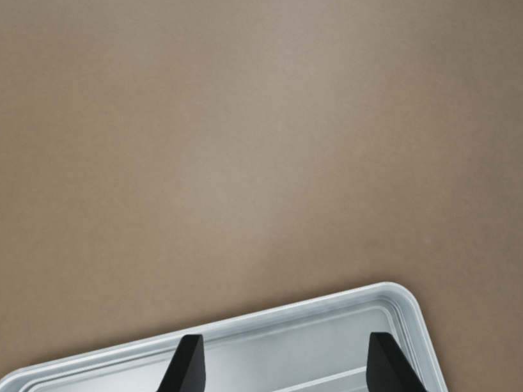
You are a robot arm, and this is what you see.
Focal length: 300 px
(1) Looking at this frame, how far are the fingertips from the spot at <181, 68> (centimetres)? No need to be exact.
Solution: 22 centimetres
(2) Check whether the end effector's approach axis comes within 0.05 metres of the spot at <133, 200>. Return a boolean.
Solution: false
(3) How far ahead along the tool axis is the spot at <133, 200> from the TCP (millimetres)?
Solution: 105 millimetres
